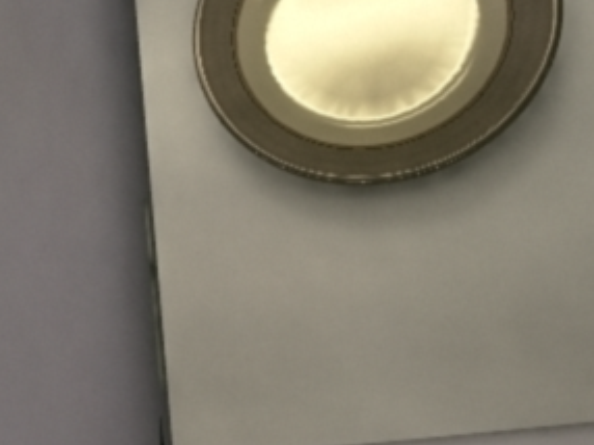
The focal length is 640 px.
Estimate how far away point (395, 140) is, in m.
0.386
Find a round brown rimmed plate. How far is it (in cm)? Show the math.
Location: (424, 73)
Opposite edges: (193, 23), (562, 23)
Size in pixels = 562 − 193 = 369 px
True size ≈ 22.5 cm
Distance from the camera = focal length × true size ÷ size in pixels = 640 × 22.5 ÷ 369 = 39.0 cm
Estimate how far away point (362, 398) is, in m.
0.364
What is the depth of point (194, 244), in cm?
42.4
